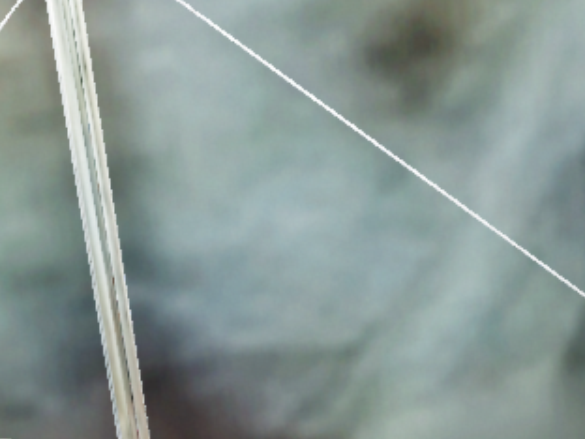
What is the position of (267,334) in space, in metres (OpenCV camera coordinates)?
(-0.018, 0.084, 1.357)

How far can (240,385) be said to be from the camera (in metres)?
1.364

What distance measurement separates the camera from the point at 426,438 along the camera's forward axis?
1.427 m

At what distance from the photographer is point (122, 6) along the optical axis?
1244 mm

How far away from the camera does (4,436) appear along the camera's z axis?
1.321 metres

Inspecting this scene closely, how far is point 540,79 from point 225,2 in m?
0.247

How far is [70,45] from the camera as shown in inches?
48.06

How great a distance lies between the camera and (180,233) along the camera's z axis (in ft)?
4.299

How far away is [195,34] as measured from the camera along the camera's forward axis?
1266mm

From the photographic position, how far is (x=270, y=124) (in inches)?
51.33

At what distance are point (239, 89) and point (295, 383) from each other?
0.233 meters

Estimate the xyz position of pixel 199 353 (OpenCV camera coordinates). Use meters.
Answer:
(-0.067, 0.097, 1.345)

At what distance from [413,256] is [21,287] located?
29.0cm

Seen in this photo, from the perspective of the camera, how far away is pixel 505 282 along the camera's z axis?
4.600 ft

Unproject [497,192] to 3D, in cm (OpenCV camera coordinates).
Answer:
(15.1, -2.0, 137.5)

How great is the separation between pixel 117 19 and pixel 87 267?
6.95 inches

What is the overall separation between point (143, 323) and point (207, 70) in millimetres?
189

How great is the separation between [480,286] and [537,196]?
79 millimetres
